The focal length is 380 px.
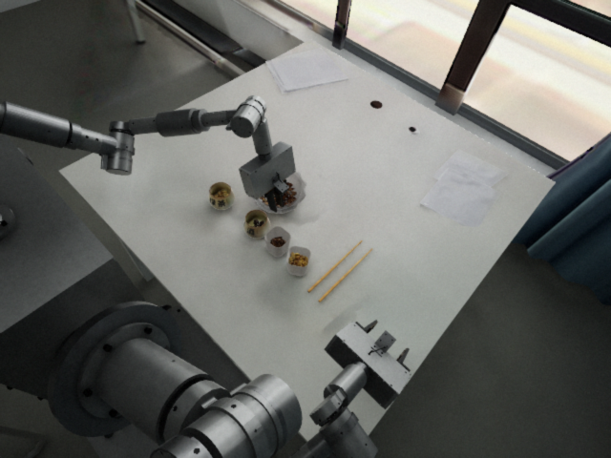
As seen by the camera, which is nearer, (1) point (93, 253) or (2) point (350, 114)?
(1) point (93, 253)

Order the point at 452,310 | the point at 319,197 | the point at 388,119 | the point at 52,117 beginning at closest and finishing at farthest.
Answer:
the point at 52,117
the point at 452,310
the point at 319,197
the point at 388,119

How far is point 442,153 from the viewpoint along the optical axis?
1.385m

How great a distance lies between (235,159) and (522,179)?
1.019m

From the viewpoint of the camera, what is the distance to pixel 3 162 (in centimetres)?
52.4

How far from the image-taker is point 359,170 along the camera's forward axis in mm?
1309

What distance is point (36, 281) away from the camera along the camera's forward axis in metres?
0.431

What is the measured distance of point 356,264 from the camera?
109.2cm

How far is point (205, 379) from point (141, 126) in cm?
70.4

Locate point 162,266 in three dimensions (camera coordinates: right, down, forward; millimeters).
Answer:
(-400, 106, 1053)

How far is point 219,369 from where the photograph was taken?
1339 millimetres

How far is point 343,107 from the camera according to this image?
4.896ft

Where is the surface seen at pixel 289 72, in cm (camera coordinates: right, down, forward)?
(-6.7, -66.5, 158.9)

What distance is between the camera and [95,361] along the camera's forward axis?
431mm

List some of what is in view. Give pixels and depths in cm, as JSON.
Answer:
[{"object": "loose sheet", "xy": [464, 206], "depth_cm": 124.9}, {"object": "cream ceramic cup", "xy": [251, 216], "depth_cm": 113.7}, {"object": "white sheets", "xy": [307, 69], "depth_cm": 161.0}, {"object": "white square cup", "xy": [290, 268], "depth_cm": 103.2}, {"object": "white sheet", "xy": [472, 167], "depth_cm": 135.2}]

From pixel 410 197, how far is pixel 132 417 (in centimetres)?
105.8

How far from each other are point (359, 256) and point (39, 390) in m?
0.811

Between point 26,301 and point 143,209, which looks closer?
point 26,301
